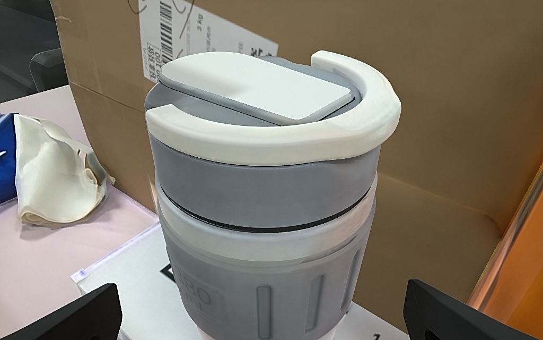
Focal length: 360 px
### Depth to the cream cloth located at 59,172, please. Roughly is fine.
approx. 42 cm

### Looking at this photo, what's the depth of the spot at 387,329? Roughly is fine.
approx. 20 cm

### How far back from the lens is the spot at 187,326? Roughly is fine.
approx. 20 cm

